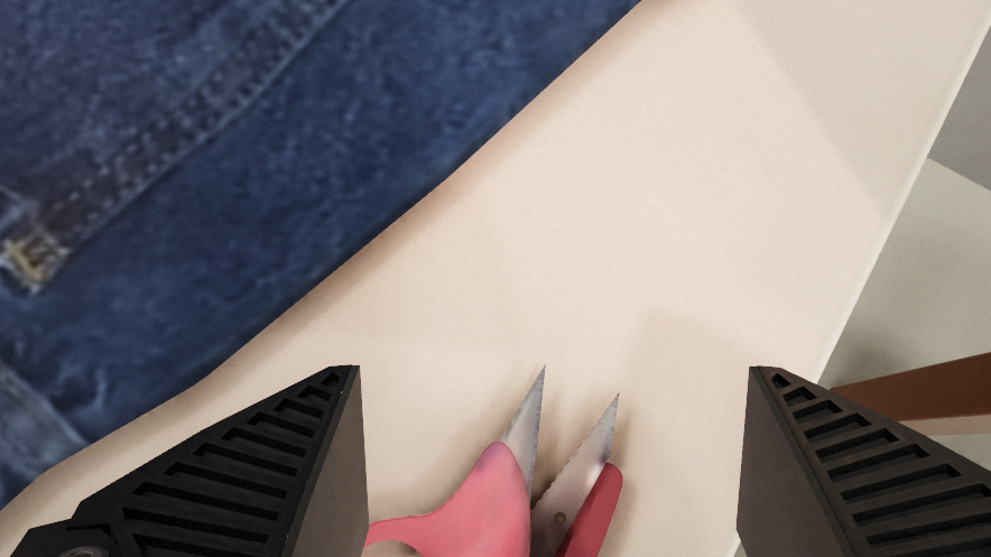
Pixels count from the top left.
left/right shift for the thread snips: 10 millimetres to the left.
L/R of the surface at (266, 297) w.r.t. gripper: Left.
the surface at (39, 464) distance from fingertips: 103 millimetres.
fingertip approach distance the thread snips: 28 millimetres.
